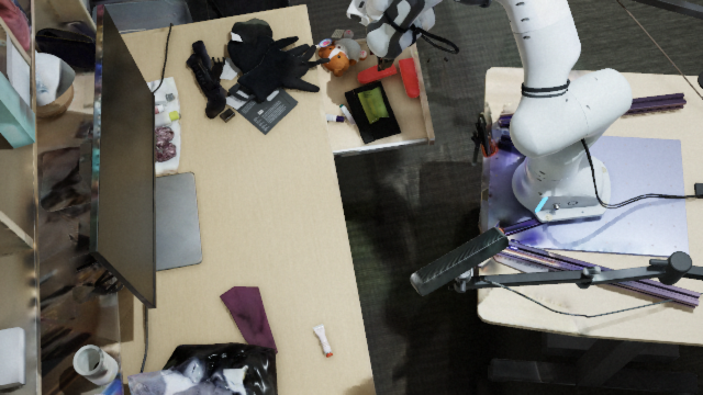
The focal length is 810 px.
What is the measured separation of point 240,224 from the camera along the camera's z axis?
1.983m

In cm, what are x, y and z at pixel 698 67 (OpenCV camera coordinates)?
(127.2, -47.8, 298.4)

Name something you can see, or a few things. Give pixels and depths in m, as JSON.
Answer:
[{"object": "black glove", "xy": [276, 68], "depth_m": 2.113}, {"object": "crumpled plastic bag", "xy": [210, 365], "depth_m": 1.807}, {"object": "white cylinder", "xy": [84, 365], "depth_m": 1.783}, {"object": "black monitor", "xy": [144, 218], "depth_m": 1.735}, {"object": "black cloth", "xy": [250, 34], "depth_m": 2.154}]

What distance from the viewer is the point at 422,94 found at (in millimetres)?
2176

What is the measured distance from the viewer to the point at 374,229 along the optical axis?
2.775 meters

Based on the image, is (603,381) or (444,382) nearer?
(603,381)

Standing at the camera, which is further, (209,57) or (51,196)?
(209,57)

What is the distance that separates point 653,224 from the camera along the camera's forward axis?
1.869 metres

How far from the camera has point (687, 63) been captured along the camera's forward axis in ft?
9.823

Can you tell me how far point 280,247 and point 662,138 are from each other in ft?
3.156

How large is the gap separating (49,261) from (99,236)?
23.25 inches

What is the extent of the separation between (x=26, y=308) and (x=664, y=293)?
1.294 metres

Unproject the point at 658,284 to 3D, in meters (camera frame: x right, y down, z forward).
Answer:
(0.672, 0.191, 1.778)

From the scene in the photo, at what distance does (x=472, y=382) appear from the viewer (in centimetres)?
255.1

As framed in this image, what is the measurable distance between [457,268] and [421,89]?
93.5 cm

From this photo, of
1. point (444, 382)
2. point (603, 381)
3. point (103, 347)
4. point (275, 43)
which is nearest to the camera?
point (103, 347)

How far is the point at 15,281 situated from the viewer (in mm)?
1425

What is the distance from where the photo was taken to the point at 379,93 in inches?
86.62
